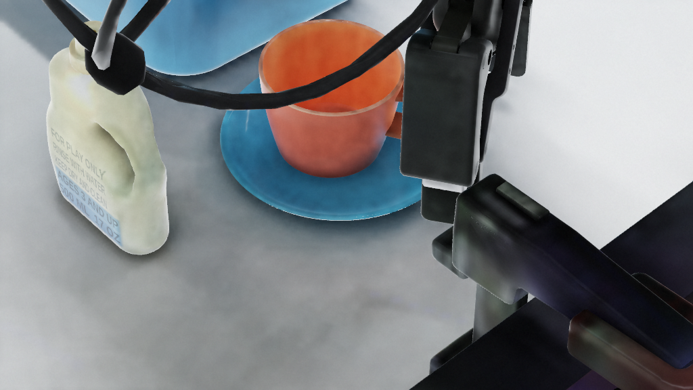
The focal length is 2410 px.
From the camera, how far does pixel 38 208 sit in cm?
97.2

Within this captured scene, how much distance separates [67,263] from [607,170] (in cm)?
22.3

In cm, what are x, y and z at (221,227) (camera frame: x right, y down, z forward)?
(-5.0, 1.3, 96.4)

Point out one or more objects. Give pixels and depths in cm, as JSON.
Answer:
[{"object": "beige toy bottle", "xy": [95, 141], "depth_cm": 92.3}]

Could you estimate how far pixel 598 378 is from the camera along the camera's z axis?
2.418 feet

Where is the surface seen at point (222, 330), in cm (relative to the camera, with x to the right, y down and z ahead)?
(-4.7, 5.2, 92.4)

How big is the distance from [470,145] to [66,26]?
0.207 m

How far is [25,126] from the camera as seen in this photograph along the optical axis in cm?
100.6

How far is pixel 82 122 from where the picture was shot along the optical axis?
0.918 meters

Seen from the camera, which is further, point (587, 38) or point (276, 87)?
point (587, 38)

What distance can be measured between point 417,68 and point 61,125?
16.2cm

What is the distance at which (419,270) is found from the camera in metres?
0.947

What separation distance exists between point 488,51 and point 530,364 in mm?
141

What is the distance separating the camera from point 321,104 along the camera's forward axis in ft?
3.286

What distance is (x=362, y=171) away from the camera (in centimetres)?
97.9

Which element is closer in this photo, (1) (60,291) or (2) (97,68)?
(2) (97,68)

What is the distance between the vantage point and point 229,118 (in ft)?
3.256

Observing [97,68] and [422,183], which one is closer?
[97,68]
